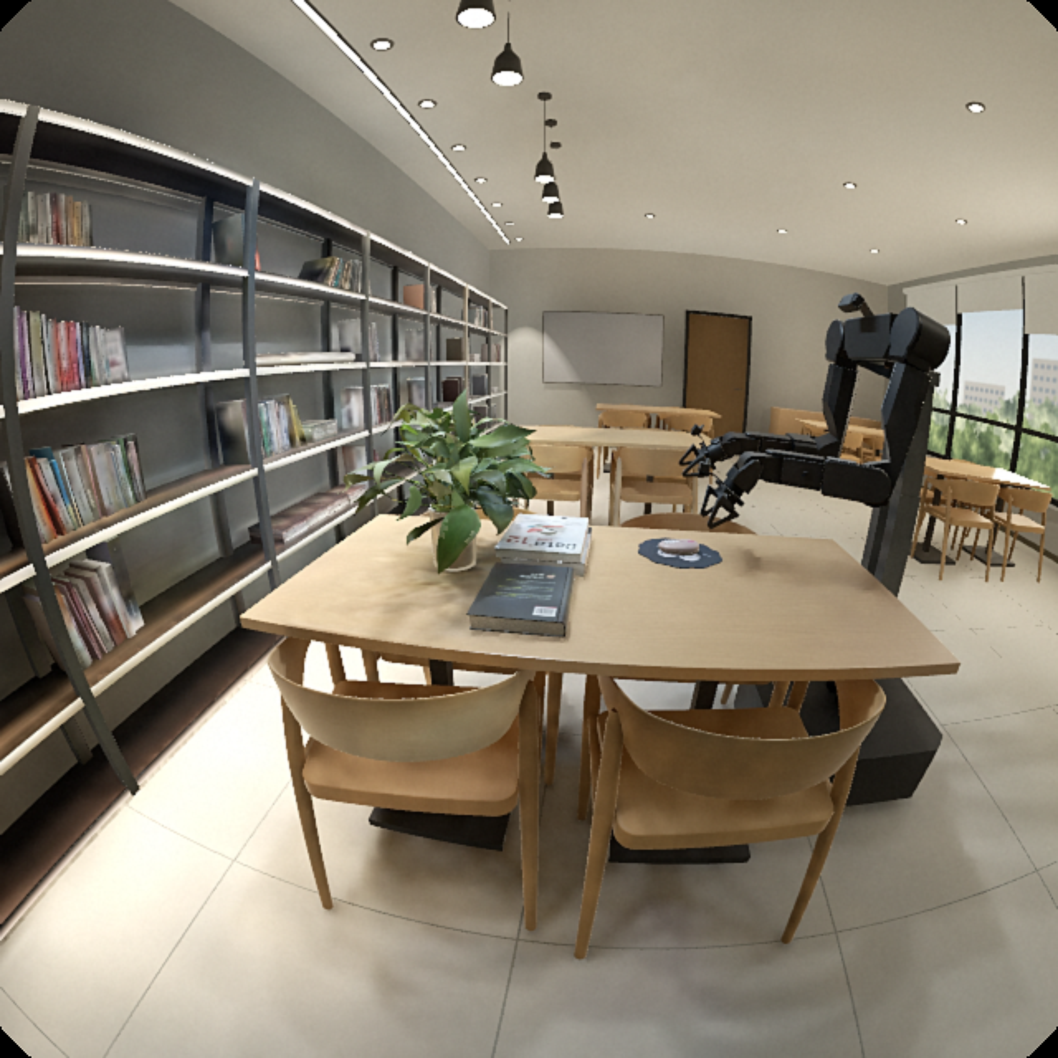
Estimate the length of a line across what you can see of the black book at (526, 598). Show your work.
True size ~ 17.9 cm
Edge pixels: (476, 595), (571, 602)
Apparent size = sqrt((571 - 476)**2 + (602 - 595)**2) = 95 px
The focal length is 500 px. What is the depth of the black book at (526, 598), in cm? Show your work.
Distance from the camera = focal length * true size / apparent size = 500 * 17.9 / 95 = 94.2 cm
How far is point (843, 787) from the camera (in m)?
0.76
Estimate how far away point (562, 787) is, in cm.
140.0
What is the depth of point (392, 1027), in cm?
64.9
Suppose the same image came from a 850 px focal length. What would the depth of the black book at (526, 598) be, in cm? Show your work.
Distance from the camera = focal length * true size / apparent size = 850 * 17.9 / 95 = 160.2 cm
